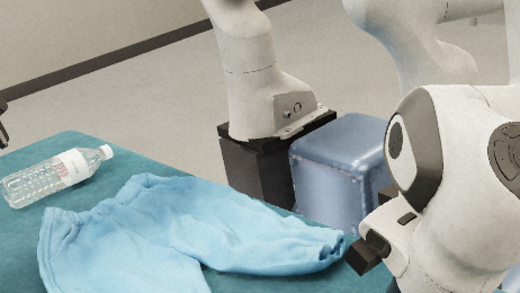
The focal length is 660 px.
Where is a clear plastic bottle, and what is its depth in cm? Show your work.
Position in the image: (35, 187)
Edge pixels: (3, 197), (103, 151)
Size in the image = √((103 − 3)² + (197 − 151)²) = 110 px
True size ≈ 21.0 cm
Depth = focal length × true size ÷ size in the image = 660 × 21.0 ÷ 110 = 126.0 cm
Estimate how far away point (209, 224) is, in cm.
103.5
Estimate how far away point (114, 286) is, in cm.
96.8
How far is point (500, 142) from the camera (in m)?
0.482
